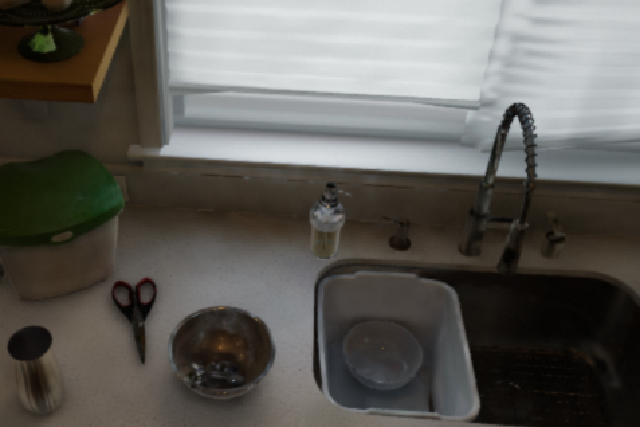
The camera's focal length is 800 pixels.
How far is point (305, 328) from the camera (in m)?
1.59
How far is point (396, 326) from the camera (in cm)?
178.9
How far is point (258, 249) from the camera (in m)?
1.76
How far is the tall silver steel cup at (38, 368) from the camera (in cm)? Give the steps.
True span ≈ 7.7 cm
Edges: (14, 376), (58, 362)
Span in pixels = √((58 - 14)² + (376 - 362)²) = 46 px
Distance = focal length × true span / span in pixels = 800 × 7.7 / 46 = 133.9 cm
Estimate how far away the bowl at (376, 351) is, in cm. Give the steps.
True span ≈ 17.0 cm
Edges: (343, 354), (422, 354)
Span in pixels = 422 - 343 = 79 px
Distance = focal length × true span / span in pixels = 800 × 17.0 / 79 = 172.2 cm
